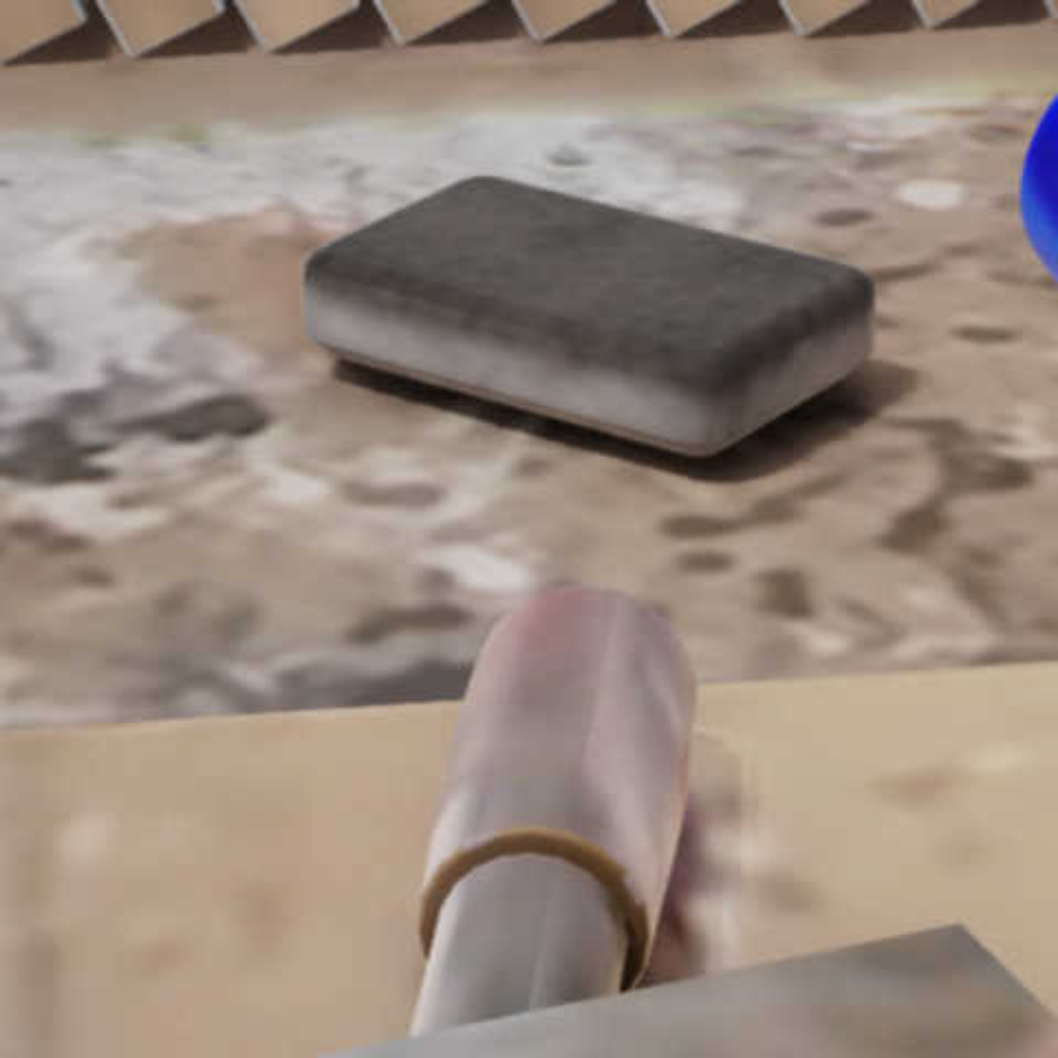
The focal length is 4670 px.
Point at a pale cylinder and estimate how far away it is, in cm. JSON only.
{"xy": [521, 902], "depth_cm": 29.5}
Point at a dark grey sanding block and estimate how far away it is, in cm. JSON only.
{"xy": [752, 347], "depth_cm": 47.6}
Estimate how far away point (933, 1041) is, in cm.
27.4
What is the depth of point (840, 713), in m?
0.35
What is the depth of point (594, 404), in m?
0.48
